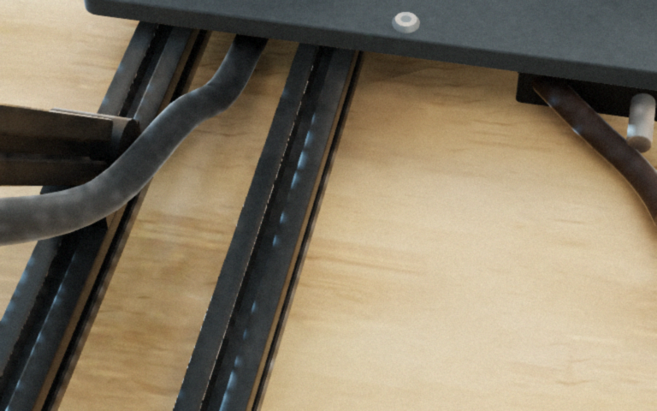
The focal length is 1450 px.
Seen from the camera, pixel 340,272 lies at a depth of 454 mm.
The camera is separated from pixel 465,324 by 440 mm.
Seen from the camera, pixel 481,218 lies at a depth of 469 mm.
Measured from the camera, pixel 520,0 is 498 mm away.
